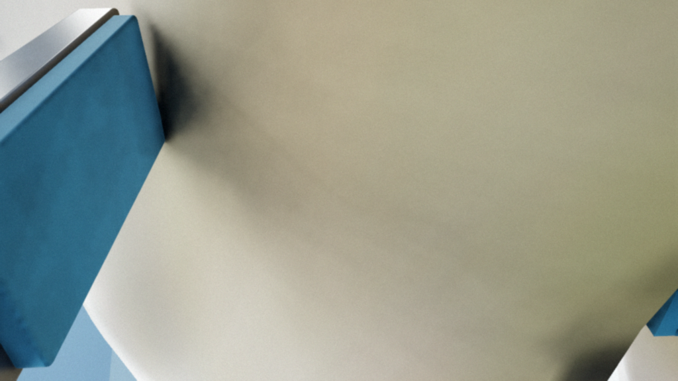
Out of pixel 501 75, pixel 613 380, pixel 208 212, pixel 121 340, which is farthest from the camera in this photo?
pixel 613 380

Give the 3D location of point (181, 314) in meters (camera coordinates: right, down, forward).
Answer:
(-0.035, 0.028, 0.113)

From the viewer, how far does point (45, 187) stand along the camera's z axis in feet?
0.16

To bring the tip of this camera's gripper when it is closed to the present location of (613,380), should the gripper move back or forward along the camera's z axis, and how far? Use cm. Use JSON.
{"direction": "forward", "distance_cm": 39.1}

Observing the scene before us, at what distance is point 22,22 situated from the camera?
0.18 meters

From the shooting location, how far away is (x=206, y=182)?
0.263 ft

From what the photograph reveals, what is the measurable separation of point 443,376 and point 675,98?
0.05 meters

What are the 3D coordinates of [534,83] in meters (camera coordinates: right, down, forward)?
(0.014, -0.008, 0.038)

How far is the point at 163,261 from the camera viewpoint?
11.0 cm

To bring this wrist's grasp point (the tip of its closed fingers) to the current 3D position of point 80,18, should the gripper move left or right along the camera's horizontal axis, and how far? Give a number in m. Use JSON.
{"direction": "left", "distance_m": 0.036}

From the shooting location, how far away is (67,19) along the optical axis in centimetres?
7.1

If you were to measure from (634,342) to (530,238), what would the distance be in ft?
0.78

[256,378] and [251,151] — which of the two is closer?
[251,151]

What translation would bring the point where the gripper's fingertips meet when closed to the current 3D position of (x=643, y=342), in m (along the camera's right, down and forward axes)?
(0.139, 0.088, 0.149)

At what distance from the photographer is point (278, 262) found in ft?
0.25

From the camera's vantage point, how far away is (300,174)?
6.2 centimetres

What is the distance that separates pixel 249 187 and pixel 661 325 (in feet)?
0.17

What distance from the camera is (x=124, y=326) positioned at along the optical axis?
0.498 feet

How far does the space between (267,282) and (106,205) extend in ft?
0.09

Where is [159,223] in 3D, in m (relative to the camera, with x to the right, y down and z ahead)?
(-0.037, 0.007, 0.104)

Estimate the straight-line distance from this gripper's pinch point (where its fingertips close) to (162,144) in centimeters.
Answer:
3.2

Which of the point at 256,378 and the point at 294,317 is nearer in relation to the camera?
the point at 294,317

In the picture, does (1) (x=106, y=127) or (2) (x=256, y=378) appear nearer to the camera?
(1) (x=106, y=127)

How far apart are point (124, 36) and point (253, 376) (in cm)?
6.6

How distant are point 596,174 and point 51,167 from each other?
5.0cm

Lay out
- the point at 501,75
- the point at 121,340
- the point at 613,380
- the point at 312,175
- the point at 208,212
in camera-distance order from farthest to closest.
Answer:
the point at 613,380 > the point at 121,340 > the point at 208,212 > the point at 312,175 > the point at 501,75

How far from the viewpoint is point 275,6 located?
5.2 cm
